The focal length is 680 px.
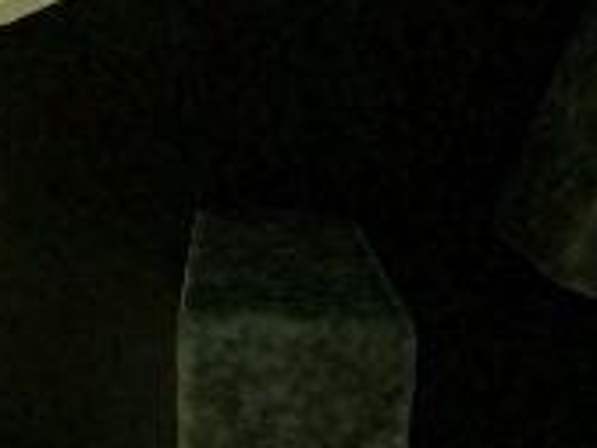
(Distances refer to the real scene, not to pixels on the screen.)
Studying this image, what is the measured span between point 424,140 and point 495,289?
35 mm

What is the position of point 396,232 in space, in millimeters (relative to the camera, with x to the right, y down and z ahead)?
(18, 2, 140)

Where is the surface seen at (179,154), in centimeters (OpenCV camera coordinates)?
(-2.4, -1.3, 13.0)

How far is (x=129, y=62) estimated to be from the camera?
0.124 meters

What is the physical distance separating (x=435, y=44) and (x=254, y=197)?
0.144ft

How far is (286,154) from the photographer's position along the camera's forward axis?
132 millimetres

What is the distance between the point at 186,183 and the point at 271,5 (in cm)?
3.7

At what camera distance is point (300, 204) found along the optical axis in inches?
5.34

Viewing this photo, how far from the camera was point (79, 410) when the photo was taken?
0.145m

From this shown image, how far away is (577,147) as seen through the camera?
11.5cm

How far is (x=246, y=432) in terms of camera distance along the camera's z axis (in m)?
0.088

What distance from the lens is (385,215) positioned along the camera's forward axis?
0.138 m

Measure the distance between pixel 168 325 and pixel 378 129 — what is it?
0.058 metres

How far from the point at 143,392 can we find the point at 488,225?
8.0 cm

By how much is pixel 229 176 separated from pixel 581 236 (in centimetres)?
6.1

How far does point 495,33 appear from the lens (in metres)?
0.129

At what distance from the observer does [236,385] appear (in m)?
0.086

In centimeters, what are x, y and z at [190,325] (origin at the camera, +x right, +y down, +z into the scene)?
(-1.4, 1.3, 8.5)
